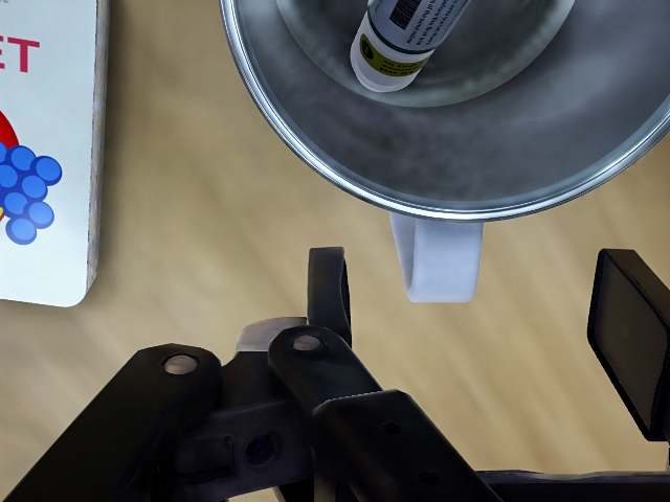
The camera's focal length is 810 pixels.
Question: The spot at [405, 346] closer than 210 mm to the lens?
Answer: no

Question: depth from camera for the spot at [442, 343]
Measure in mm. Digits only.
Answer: 272

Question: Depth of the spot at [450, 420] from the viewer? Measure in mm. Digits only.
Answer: 285

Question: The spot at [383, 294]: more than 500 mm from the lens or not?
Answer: no

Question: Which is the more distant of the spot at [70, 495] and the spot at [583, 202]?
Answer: spot at [583, 202]

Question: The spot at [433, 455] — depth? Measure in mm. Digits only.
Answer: 89

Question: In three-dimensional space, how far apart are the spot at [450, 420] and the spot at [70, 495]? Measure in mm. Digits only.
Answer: 211

